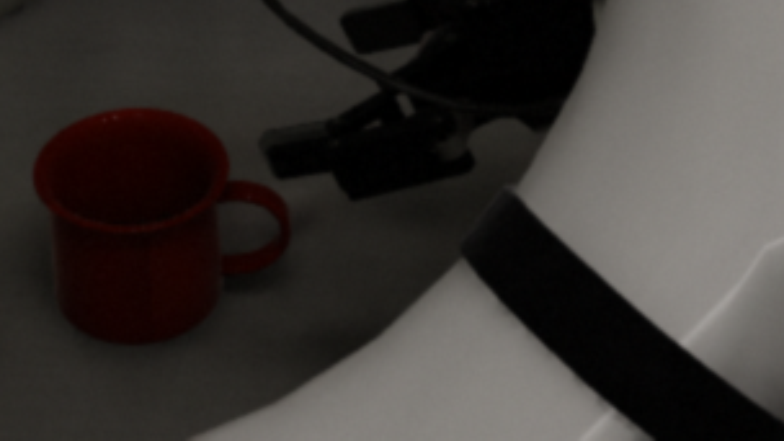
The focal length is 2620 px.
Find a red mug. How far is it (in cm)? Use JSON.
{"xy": [153, 284], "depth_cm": 120.2}
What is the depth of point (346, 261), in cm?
127.3
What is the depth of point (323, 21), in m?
1.438
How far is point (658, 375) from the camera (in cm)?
39.1
